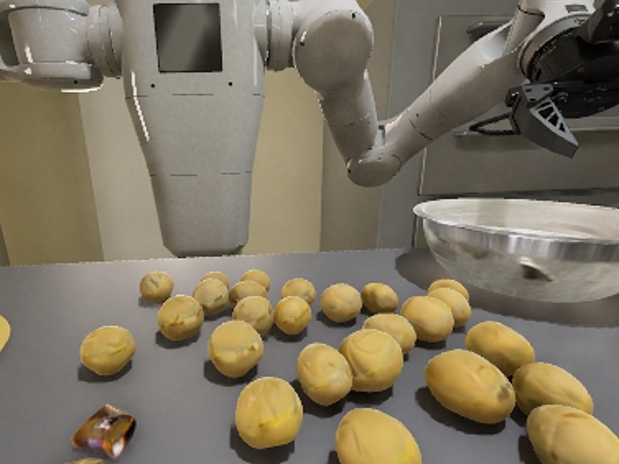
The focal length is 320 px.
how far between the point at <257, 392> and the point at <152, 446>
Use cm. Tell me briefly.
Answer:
About 6.3 cm.
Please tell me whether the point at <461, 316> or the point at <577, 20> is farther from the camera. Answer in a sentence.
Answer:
That would be the point at <577, 20>.
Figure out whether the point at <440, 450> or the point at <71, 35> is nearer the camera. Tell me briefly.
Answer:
Should be the point at <440, 450>.
